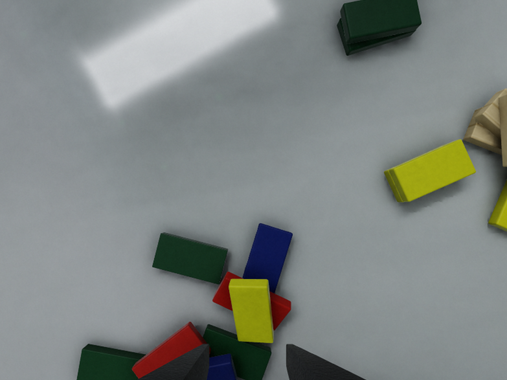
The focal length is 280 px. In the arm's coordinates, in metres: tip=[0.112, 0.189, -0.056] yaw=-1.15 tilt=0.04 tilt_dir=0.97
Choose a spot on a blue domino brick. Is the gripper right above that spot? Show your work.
Blue domino brick: pixel (267, 263)
Spot straight below the gripper: (247, 318)
Gap right in the picture ≈ 0.012 m
Gap up in the picture ≈ 0.029 m
Picture right, in the arm's axes = (cos(yaw), sin(yaw)) = (cos(-1.15), sin(-1.15)) = (0.408, -0.913)
Picture up, in the arm's axes = (-sin(yaw), cos(yaw)) = (0.913, 0.408)
Move = gap right × picture right + gap up × picture up = 0.012 × (0.408, -0.913) + 0.029 × (0.913, 0.408) = (0.031, 0.001) m
New position = tip + move = (0.112, 0.189) + (0.031, 0.001) = (0.143, 0.190) m
Length of the move = √(0.031² + 0.001²) = 0.031 m
Lined up (within 0.02 m)? 0.031 ≥ 0.02, so no
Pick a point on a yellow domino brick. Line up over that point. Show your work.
Yellow domino brick: pixel (253, 301)
Spot straight below the gripper: (247, 318)
Gap right in the picture ≈ 0.003 m
Gap up in the picture ≈ 0.012 m
Picture right, in the arm's axes = (cos(yaw), sin(yaw)) = (cos(-1.15), sin(-1.15)) = (0.408, -0.913)
Picture up, in the arm's axes = (-sin(yaw), cos(yaw)) = (0.913, 0.408)
Move = gap right × picture right + gap up × picture up = 0.003 × (0.408, -0.913) + 0.012 × (0.913, 0.408) = (0.012, 0.002) m
New position = tip + move = (0.112, 0.189) + (0.012, 0.002) = (0.124, 0.191) m
Length of the move = √(0.012² + 0.002²) = 0.012 m
Lined up already (within 0.02 m)? 0.012 < 0.02, so yes
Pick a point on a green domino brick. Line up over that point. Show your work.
Green domino brick: pixel (201, 257)
Spot straight below the gripper: (247, 318)
Gap right in the picture ≈ -0.028 m
Gap up in the picture ≈ 0.032 m
Picture right, in the arm's axes = (cos(yaw), sin(yaw)) = (cos(-1.15), sin(-1.15)) = (0.408, -0.913)
Picture up, in the arm's axes = (-sin(yaw), cos(yaw)) = (0.913, 0.408)
Move = gap right × picture right + gap up × picture up = -0.028 × (0.408, -0.913) + 0.032 × (0.913, 0.408) = (0.018, 0.039) m
New position = tip + move = (0.112, 0.189) + (0.018, 0.039) = (0.130, 0.228) m
Length of the move = √(0.018² + 0.039²) = 0.043 m
Lined up already (within 0.02 m)? 0.043 ≥ 0.02, so no
